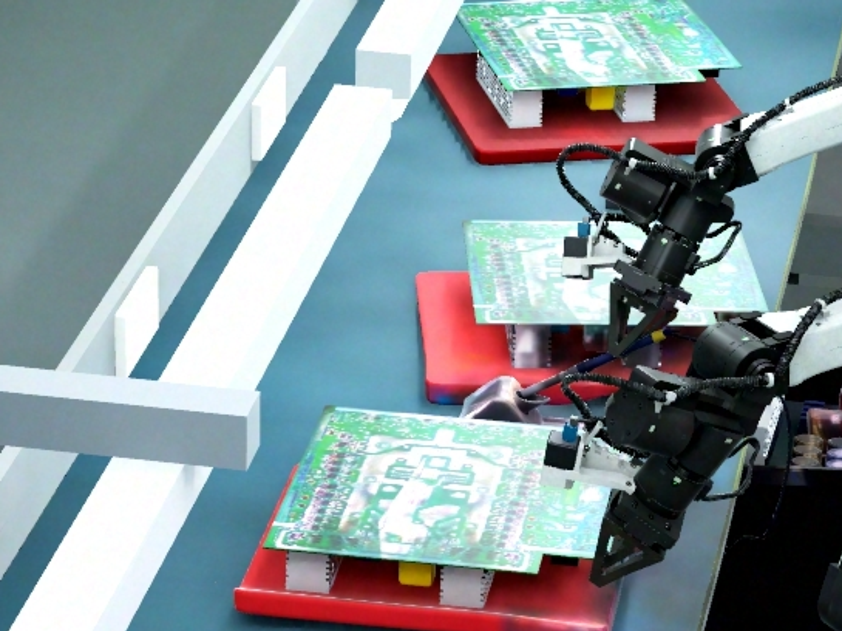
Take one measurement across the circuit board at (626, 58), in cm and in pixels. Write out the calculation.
Real span ≈ 35.5 cm
Opposite edges: (477, 65), (732, 54)
Span in pixels = √((732 − 477)² + (65 − 54)²) = 255 px
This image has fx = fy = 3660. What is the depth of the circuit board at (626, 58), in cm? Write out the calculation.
Distance = focal length × real span / span in pixels = 3660 × 35.5 / 255 = 509.5 cm
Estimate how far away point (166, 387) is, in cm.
220.3
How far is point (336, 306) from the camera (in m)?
4.47
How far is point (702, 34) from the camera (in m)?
5.14
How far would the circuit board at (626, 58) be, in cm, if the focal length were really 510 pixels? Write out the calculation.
Distance = focal length × real span / span in pixels = 510 × 35.5 / 255 = 71.0 cm
